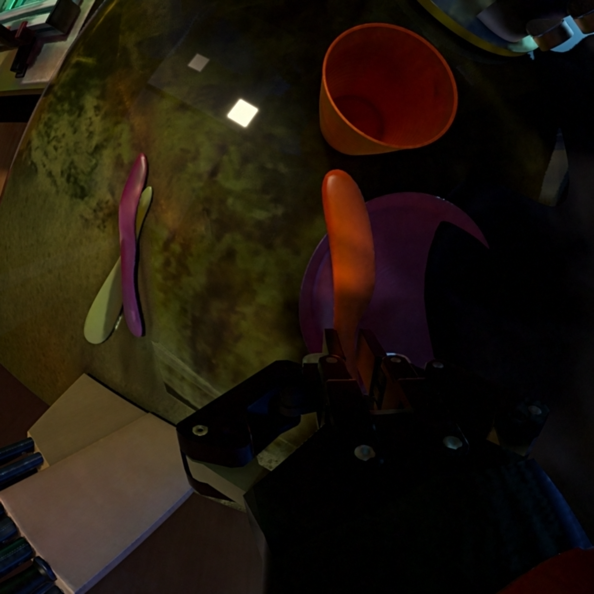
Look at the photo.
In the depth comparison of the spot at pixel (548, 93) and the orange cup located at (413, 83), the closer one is the orange cup located at (413, 83).
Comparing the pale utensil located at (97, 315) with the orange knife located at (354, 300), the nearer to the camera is the orange knife.
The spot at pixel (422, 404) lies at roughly 8.7 cm from the camera.
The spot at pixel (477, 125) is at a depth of 21.8 cm.
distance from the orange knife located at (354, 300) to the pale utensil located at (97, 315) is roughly 24.7 cm
